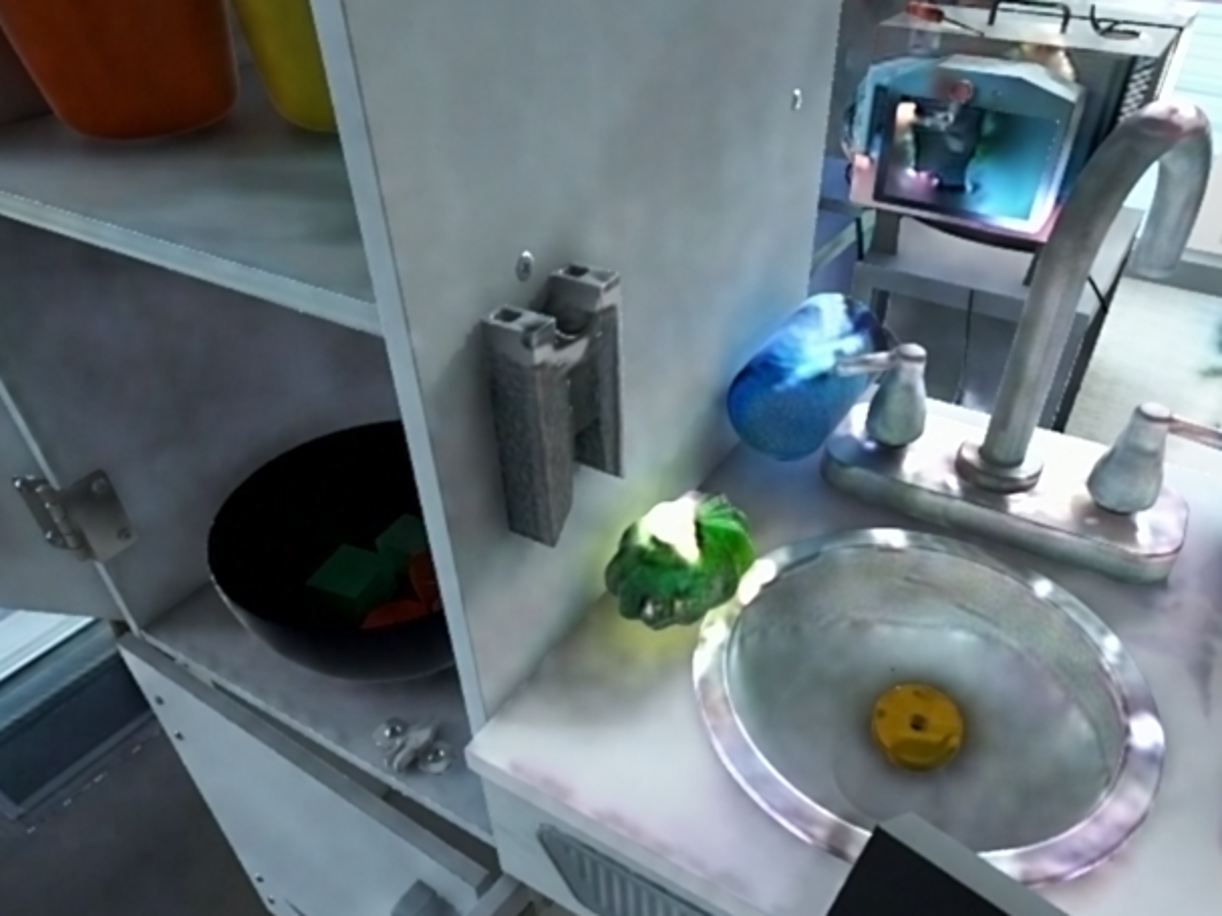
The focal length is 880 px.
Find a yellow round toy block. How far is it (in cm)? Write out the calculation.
Position in the image: (904, 737)
Opposite edges: (871, 728), (962, 728)
Apparent size = 962 - 871 = 91 px
Real size ~ 3.7 cm
Depth = focal length * real size / apparent size = 880 * 3.7 / 91 = 35.8 cm
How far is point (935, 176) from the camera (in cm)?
150.3
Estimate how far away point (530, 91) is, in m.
0.224
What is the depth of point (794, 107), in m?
0.371
